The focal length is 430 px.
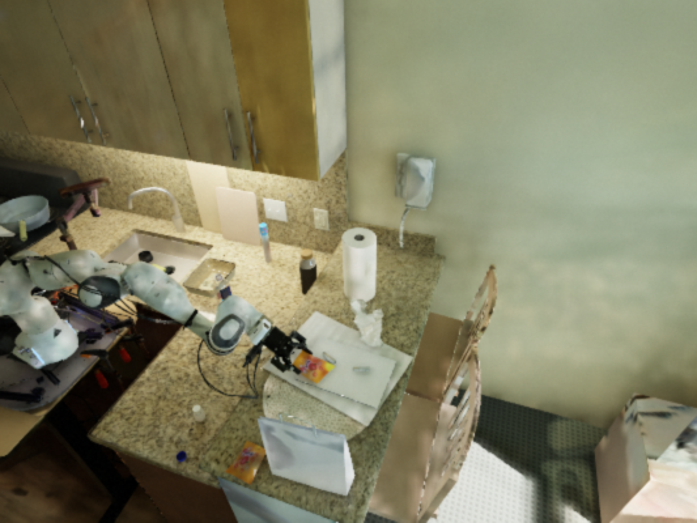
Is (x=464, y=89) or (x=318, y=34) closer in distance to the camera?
(x=318, y=34)

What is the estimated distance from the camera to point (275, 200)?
2091mm

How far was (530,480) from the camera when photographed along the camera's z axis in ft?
6.955

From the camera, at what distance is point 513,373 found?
7.567 feet

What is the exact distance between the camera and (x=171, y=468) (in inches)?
53.87

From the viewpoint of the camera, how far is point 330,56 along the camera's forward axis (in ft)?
4.793

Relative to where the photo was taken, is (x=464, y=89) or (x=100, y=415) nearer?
(x=464, y=89)

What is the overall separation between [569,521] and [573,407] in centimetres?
56.7

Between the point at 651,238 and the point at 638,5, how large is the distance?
32.40 inches

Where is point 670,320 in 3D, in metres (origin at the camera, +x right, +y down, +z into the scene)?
(1.364, 0.252, 1.785)

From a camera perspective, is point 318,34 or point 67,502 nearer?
point 318,34

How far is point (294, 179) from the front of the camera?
6.501 feet

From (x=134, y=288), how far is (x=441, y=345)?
1.257 m

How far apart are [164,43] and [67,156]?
1334 mm

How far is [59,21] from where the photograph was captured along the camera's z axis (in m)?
1.544

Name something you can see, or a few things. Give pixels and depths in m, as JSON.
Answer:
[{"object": "orange snack packet", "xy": [307, 365], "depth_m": 1.456}, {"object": "white sheet", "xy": [332, 327], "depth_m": 1.640}, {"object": "cabinet door", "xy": [209, 85], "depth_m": 1.496}, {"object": "white wall-mounted block", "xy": [416, 170], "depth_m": 1.693}]

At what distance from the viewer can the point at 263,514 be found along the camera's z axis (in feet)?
4.501

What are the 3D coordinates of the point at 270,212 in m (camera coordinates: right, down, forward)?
(-0.385, -0.242, 2.131)
